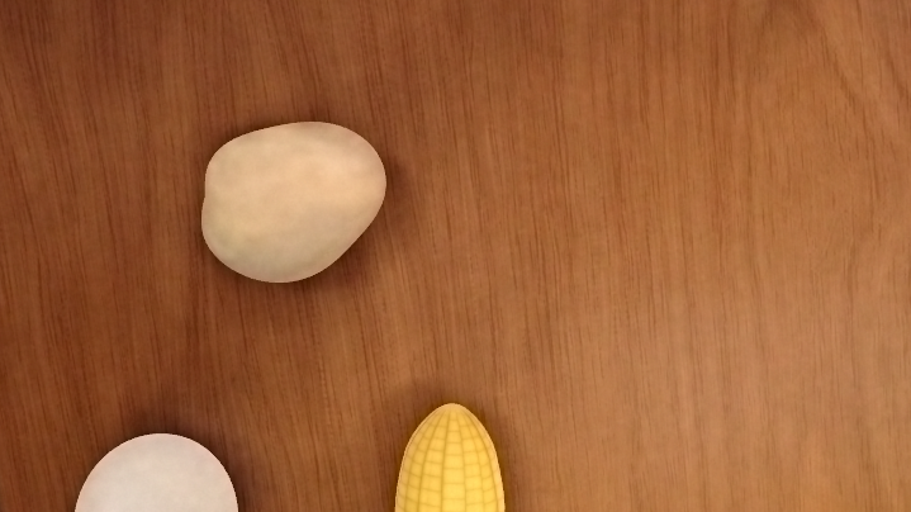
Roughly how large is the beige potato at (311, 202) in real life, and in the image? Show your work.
Actual span: about 4.7 cm
Opposite edges: (204, 202), (382, 202)
Span in pixels = 382 - 204 = 178 px
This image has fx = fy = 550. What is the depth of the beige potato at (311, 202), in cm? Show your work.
Distance from the camera = focal length * actual span / span in pixels = 550 * 4.7 / 178 = 14.5 cm
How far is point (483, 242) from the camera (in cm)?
17.5
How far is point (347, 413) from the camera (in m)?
0.181
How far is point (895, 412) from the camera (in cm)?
17.6
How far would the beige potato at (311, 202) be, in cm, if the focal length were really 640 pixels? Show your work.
Distance from the camera = focal length * actual span / span in pixels = 640 * 4.7 / 178 = 16.9 cm
